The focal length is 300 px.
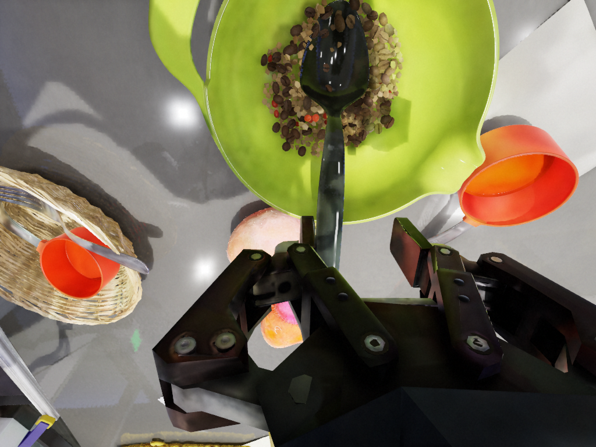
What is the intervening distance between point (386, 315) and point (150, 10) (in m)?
0.21

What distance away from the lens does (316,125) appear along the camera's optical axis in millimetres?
284

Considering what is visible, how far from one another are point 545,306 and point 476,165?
6.18 inches

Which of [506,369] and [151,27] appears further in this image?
[151,27]

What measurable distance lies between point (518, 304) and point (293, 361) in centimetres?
9.6

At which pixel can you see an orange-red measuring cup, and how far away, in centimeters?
(511, 188), 31.2 centimeters

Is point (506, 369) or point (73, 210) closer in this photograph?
point (506, 369)

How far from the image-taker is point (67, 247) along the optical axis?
1.153ft

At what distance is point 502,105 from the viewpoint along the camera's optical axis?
0.28 meters

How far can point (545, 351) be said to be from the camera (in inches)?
4.01

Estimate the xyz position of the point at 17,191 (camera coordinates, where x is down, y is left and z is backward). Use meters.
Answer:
(-0.034, 0.302, -0.321)

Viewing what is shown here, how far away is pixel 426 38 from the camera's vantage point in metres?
0.23

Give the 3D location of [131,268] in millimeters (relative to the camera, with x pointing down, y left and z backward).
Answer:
(45, 169, -301)

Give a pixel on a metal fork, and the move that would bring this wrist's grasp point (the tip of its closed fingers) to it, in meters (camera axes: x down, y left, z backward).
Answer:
(130, 260), offset (0.033, 0.197, -0.122)

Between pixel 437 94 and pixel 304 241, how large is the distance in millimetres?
189

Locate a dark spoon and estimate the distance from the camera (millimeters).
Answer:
[345, 78], 255 millimeters

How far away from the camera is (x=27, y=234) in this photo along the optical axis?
0.32 m

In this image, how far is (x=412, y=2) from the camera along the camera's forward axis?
0.21 meters

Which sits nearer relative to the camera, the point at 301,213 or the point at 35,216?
the point at 301,213

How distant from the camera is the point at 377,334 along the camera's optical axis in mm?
75
